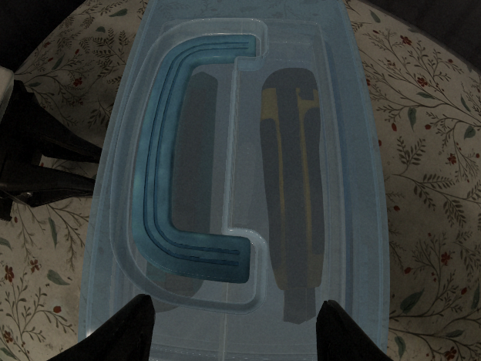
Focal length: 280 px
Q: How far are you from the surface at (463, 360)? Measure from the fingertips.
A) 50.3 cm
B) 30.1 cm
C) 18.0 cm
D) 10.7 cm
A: B
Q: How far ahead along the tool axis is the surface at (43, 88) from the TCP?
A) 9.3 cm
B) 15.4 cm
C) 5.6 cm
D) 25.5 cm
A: D
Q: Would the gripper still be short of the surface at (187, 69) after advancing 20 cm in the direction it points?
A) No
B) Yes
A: A
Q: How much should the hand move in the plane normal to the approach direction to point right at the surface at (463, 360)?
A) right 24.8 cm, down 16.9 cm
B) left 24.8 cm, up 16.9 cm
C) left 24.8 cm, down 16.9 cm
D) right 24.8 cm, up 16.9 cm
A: A
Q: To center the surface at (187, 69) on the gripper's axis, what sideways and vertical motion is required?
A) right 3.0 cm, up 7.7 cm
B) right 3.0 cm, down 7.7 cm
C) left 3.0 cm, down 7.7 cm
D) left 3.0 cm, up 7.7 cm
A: D
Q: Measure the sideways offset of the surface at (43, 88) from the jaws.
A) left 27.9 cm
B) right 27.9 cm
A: A
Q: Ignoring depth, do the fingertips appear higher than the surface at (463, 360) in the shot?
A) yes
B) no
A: A
